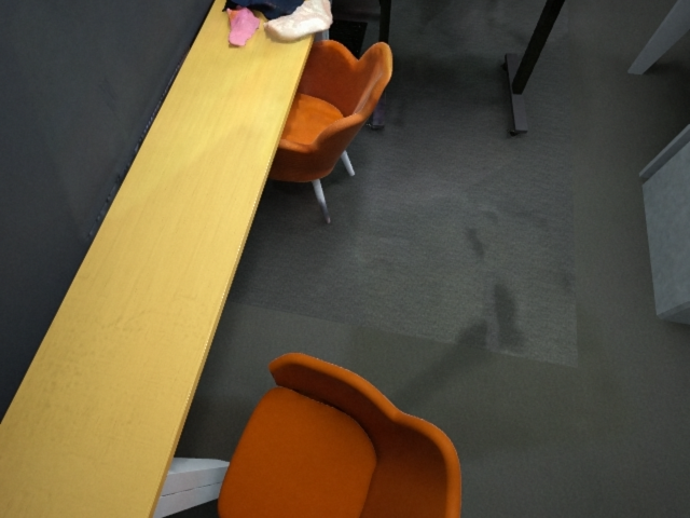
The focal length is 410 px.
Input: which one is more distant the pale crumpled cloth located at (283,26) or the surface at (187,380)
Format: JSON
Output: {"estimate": "pale crumpled cloth located at (283,26)"}
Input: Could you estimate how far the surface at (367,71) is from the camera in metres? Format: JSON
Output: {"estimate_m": 1.65}
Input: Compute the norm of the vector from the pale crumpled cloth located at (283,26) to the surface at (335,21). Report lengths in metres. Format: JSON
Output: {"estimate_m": 1.40}
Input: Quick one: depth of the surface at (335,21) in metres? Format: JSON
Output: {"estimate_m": 2.80}
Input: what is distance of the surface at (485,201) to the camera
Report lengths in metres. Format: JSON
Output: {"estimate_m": 2.18}
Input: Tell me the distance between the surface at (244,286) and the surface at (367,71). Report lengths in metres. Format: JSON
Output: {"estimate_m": 1.11}
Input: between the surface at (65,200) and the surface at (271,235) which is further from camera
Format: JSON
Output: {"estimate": "surface at (271,235)"}
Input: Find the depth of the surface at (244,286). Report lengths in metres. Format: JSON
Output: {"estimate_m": 2.01}
